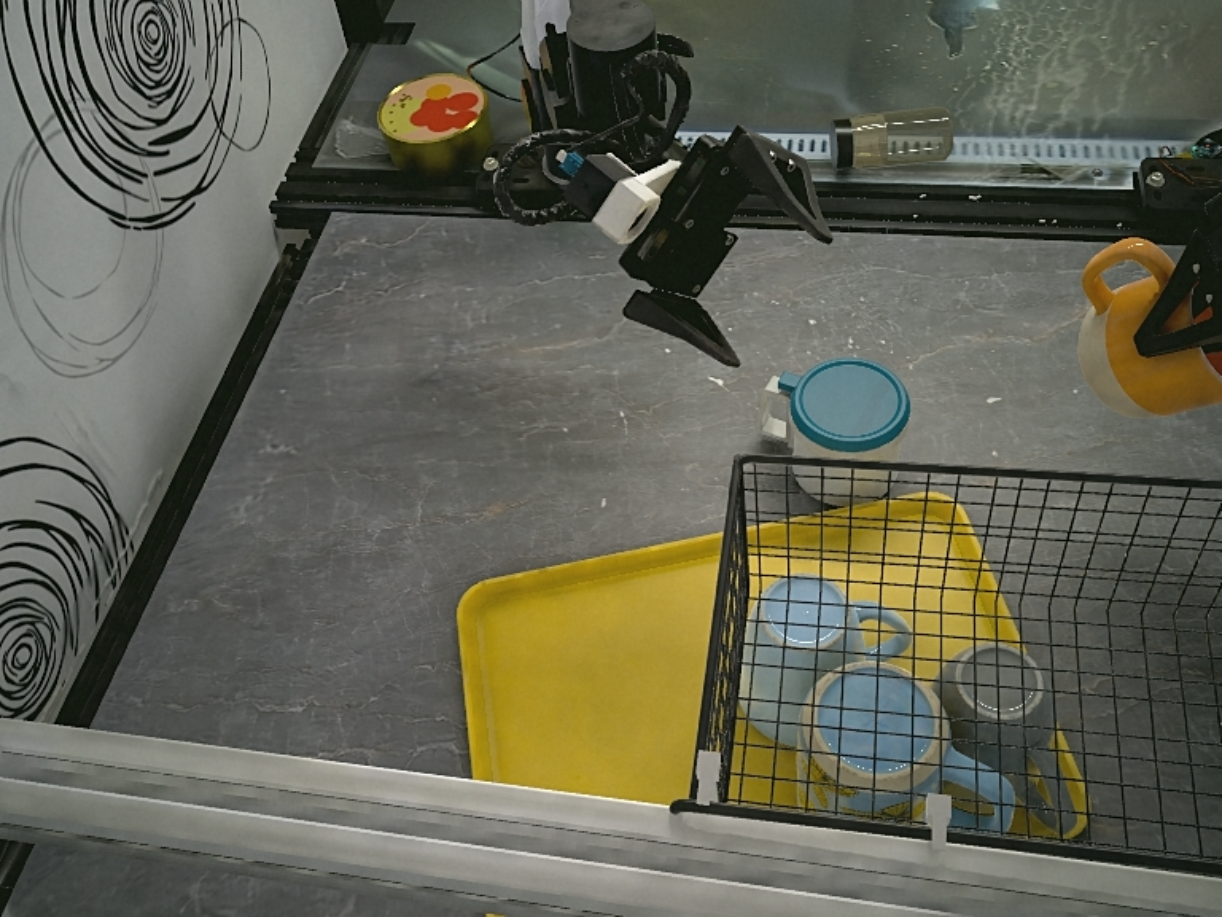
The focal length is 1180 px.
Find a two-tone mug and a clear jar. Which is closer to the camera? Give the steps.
Two-tone mug: at (1186, 386), depth ≈ 71.5 cm
Clear jar: at (926, 128), depth ≈ 108.0 cm
Comparison: 71.5 < 108.0
Answer: two-tone mug
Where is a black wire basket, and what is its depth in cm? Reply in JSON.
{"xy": [731, 524], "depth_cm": 43.3}
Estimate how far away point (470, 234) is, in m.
1.136
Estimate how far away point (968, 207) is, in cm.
108.0
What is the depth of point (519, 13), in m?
1.351
